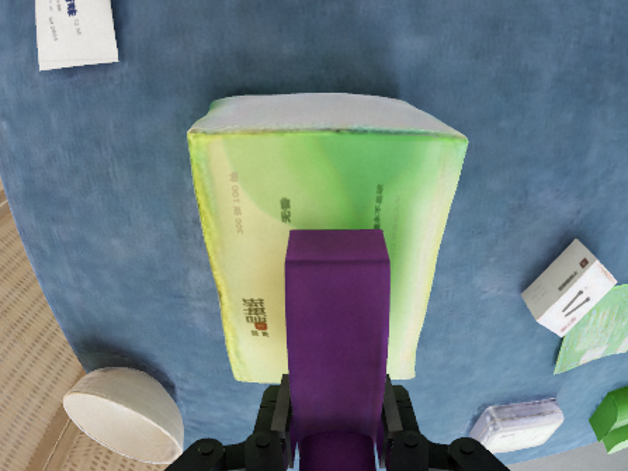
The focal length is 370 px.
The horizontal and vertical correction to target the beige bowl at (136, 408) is 0.154m left and 0.090m down.
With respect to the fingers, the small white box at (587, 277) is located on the right.
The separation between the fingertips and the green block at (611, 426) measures 0.398m.
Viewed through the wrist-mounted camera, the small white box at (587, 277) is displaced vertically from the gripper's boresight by 0.024m up.
